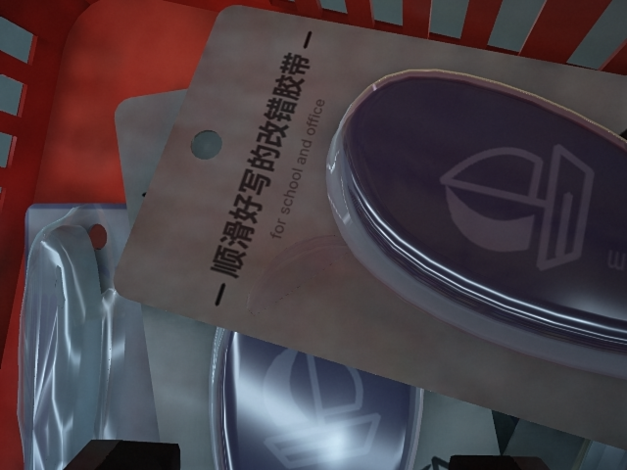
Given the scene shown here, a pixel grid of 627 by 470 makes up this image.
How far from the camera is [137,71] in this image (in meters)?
0.141

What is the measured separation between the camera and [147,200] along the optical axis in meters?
0.105

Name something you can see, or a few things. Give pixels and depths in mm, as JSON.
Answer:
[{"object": "correction tape package", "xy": [510, 240], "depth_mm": 81}]

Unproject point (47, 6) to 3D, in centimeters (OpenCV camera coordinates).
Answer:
(-7.3, -6.3, 13.4)

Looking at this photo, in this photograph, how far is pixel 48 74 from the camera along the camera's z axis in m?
0.142

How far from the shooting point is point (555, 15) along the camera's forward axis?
9.4 centimetres

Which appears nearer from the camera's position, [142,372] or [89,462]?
[89,462]

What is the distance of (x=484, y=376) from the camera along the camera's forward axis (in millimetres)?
89

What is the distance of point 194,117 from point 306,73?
0.088ft

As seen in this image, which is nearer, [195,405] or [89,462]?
[89,462]

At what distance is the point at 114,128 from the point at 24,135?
0.025 meters

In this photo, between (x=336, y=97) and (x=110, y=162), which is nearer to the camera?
(x=336, y=97)

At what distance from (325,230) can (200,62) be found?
0.166ft

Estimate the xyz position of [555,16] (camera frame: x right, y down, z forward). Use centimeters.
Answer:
(4.7, -4.2, 9.4)

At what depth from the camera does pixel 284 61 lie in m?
0.111

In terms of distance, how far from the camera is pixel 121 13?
14.1cm

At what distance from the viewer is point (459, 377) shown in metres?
0.089

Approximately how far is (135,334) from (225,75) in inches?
2.71
